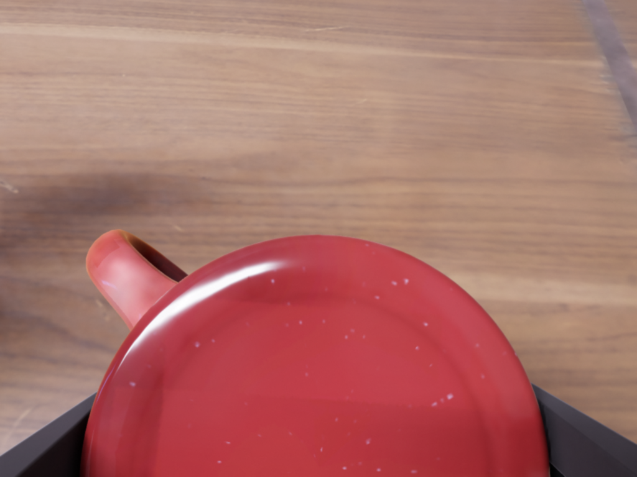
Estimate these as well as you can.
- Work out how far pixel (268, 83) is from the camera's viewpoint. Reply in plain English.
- The distance from the camera to pixel (268, 83) is 12.3 inches.
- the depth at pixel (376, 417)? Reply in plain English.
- The range from the camera to pixel (376, 417) is 3.4 inches.
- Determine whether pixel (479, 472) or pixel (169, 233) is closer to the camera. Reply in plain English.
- Of pixel (479, 472) and pixel (169, 233), the shallower in depth is pixel (479, 472).
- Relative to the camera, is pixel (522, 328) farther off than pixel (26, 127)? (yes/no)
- no
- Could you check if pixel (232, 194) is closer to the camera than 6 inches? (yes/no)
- no
